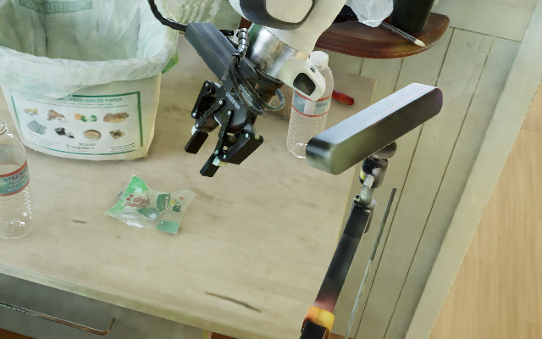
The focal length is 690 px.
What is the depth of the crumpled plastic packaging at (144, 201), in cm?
110.0
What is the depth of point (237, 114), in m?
0.950
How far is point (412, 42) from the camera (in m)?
1.219
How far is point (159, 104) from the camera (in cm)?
125.3
